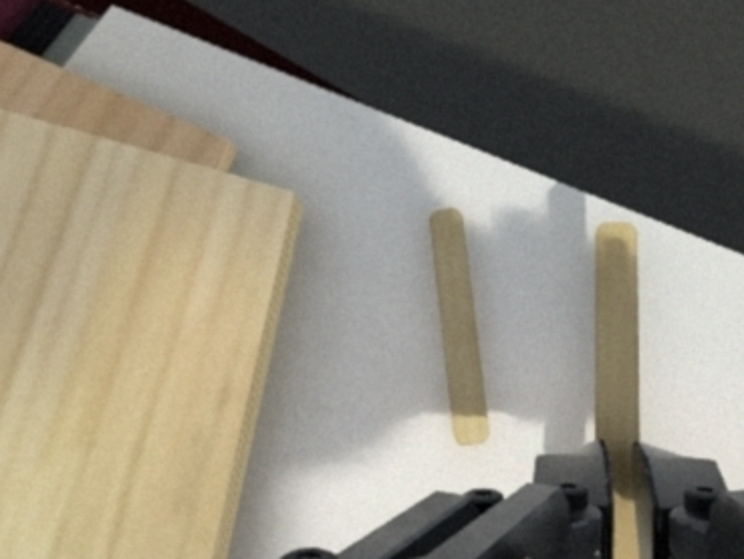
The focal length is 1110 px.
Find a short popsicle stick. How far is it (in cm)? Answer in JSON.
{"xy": [448, 265], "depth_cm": 28.1}
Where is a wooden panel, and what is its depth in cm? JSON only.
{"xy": [45, 457], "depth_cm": 25.0}
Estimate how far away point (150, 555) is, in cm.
24.1
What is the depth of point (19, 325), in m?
0.262
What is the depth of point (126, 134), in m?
0.293
